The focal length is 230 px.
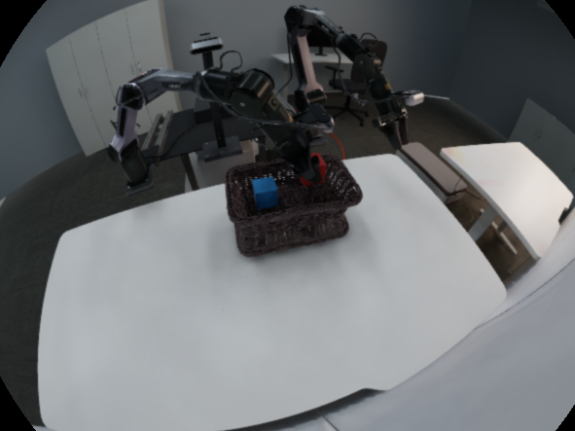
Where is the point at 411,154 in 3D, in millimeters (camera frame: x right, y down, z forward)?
(1082, -548, 1774)

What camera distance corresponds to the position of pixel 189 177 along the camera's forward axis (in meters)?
0.961

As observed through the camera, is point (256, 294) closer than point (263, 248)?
Yes

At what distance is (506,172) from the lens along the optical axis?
2.720ft

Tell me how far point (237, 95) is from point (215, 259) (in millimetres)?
382

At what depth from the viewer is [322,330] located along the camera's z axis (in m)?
0.424

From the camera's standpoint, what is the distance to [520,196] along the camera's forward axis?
0.705m

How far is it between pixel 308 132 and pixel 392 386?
53.2 cm

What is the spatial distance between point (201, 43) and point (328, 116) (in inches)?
15.98

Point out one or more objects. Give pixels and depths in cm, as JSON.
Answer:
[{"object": "blue cube", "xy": [268, 192], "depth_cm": 48.9}]

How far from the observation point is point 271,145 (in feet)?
7.505

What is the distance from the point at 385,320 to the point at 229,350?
13.19 inches

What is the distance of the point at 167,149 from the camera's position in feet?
2.771

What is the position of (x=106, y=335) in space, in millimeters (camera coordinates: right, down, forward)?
(-445, 285, 383)

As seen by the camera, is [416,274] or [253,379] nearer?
[253,379]

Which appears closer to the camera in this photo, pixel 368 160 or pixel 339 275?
pixel 339 275

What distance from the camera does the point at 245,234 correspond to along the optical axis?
1.722 feet

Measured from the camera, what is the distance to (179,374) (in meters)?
0.352
